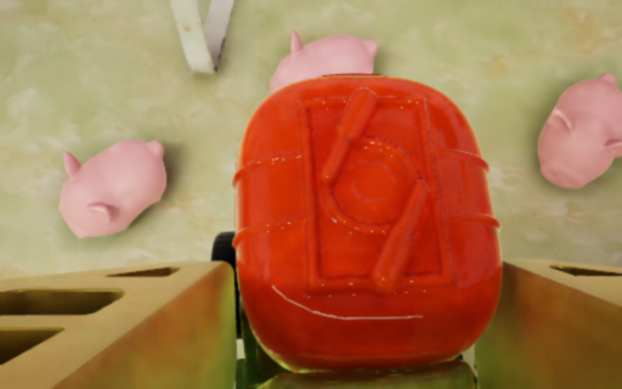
farthest of the surface at [242, 148] and the surface at [119, 13]	surface at [119, 13]
the surface at [62, 82] camera range (cm)	30.2
distance from the surface at [67, 322] to the pink plastic toy pig at [595, 119] (cm)	26.3
